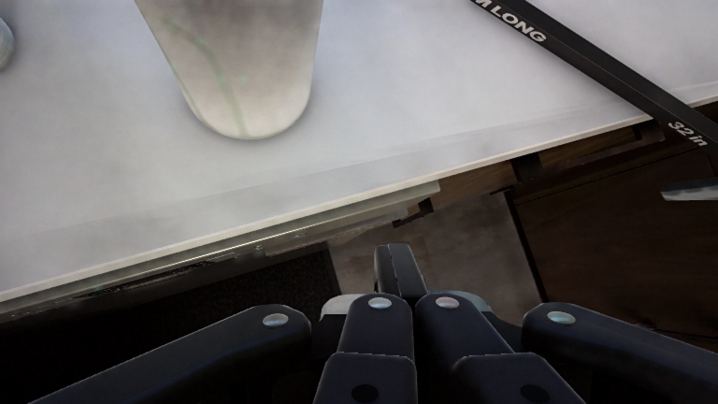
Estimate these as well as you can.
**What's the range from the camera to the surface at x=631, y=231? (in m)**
around 0.842 meters

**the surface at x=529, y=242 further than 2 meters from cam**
no

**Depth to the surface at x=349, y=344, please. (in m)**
around 0.062 meters

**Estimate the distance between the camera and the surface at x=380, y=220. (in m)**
around 0.494 meters

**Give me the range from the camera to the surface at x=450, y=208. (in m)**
around 1.284 meters

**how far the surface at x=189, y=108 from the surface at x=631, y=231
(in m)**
around 0.871 meters

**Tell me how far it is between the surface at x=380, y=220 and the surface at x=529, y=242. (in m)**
around 0.849 meters

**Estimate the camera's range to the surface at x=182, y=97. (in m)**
around 0.338 meters

